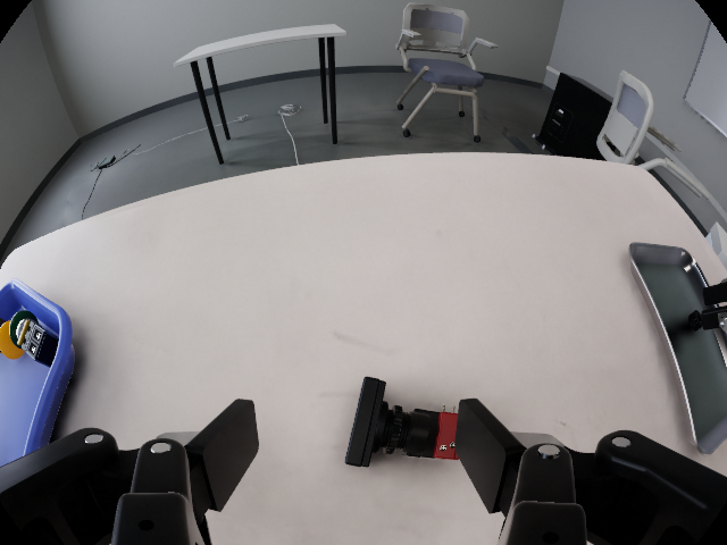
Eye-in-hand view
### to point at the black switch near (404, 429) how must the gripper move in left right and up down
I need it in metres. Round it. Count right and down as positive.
0.02, 0.02

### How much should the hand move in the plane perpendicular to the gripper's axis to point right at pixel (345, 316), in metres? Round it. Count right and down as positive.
-0.01, -0.03

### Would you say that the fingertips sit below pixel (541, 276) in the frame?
Yes

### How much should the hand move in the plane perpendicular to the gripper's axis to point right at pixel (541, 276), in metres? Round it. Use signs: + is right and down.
0.15, -0.05

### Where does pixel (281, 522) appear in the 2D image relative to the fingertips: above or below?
Below

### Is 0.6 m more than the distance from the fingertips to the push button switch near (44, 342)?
Yes

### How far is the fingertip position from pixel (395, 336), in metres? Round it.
0.09

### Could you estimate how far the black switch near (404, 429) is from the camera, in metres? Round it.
0.13

